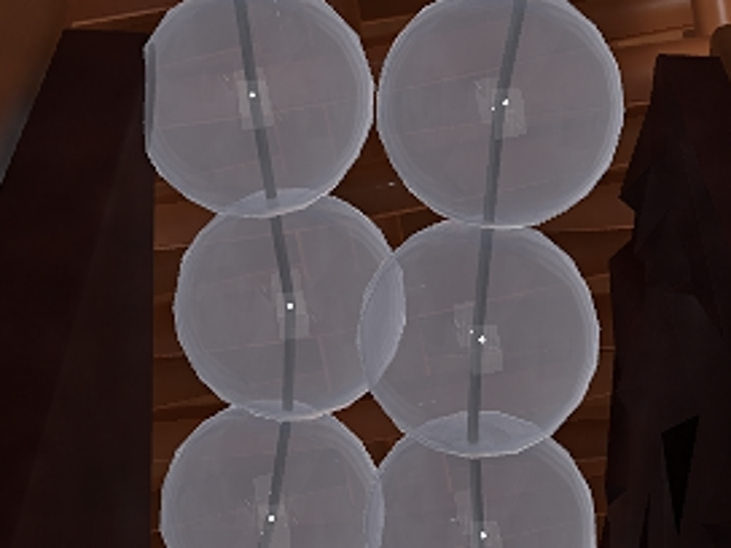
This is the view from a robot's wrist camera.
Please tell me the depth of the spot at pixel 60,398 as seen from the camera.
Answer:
0.052 m
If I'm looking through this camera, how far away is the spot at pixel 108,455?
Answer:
0.064 m
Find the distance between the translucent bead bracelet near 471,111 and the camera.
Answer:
0.067 m
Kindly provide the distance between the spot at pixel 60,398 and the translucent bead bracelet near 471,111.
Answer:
0.020 m
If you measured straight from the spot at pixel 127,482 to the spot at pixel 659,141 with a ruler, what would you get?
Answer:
0.020 m
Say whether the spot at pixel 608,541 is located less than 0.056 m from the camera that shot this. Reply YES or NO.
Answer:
NO
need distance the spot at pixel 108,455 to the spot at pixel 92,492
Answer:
0.004 m
